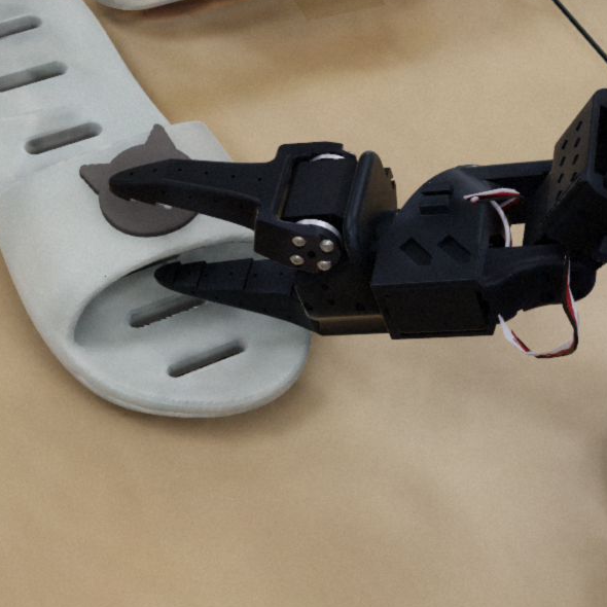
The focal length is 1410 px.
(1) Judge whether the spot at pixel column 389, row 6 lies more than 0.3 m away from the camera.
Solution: yes
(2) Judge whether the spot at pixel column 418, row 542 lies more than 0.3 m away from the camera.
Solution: yes
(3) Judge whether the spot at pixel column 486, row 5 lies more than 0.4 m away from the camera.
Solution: yes
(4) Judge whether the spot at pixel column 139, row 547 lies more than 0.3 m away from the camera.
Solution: yes
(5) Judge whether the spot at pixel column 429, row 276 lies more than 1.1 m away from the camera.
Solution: no
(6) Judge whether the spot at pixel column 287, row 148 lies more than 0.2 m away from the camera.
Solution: yes
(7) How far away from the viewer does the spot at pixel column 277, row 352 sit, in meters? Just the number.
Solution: 0.569
